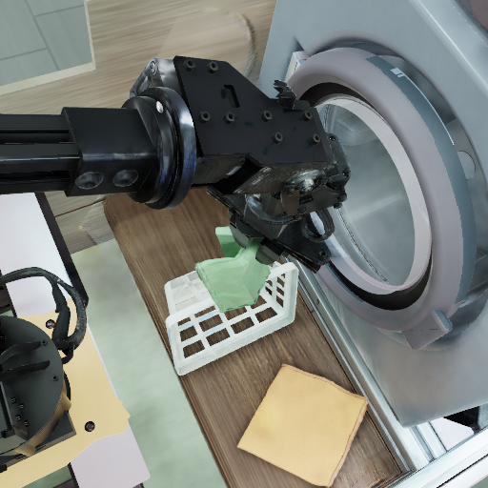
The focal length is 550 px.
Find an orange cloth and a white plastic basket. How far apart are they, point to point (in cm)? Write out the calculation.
Orange cloth: pixel (280, 431), depth ≈ 57.6 cm
White plastic basket: pixel (193, 299), depth ≈ 61.7 cm
Difference across the image ≈ 16.5 cm
Depth difference = 61.7 - 57.6 = 4.1 cm
Total distance = sqrt(difference across the image^2 + depth difference^2) = sqrt(16.5^2 + 4.1^2) = 17.0 cm
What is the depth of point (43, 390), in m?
0.386
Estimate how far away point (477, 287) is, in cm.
50.3
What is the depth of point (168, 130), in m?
0.203
